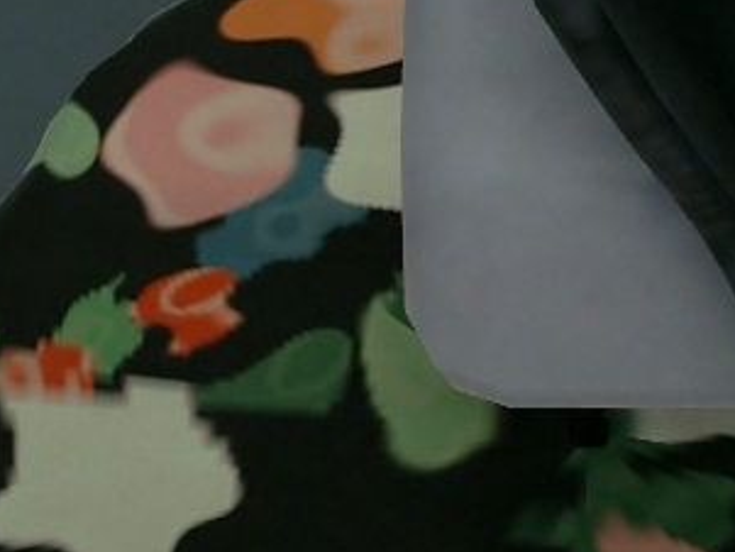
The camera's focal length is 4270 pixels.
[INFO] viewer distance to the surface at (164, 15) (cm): 41.9
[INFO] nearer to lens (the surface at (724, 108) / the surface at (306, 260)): surface at (724, 108)
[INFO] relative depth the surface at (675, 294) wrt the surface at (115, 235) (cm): -8.5
